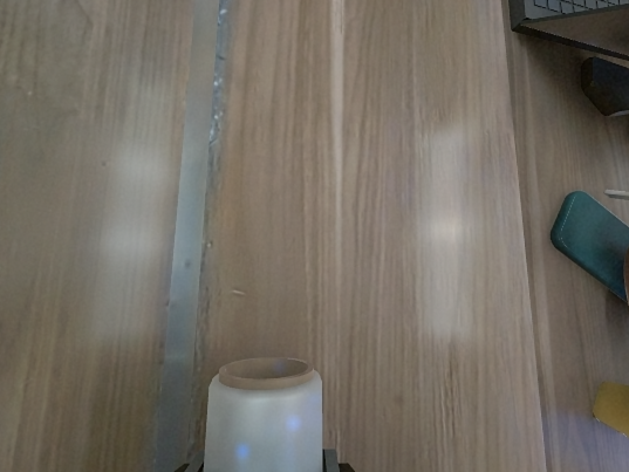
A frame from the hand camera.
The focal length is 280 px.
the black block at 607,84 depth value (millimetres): 349
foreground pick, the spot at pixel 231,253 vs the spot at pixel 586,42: spot at pixel 231,253
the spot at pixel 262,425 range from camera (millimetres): 96
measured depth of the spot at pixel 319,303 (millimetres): 194
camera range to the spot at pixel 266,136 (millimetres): 204
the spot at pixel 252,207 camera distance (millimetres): 193
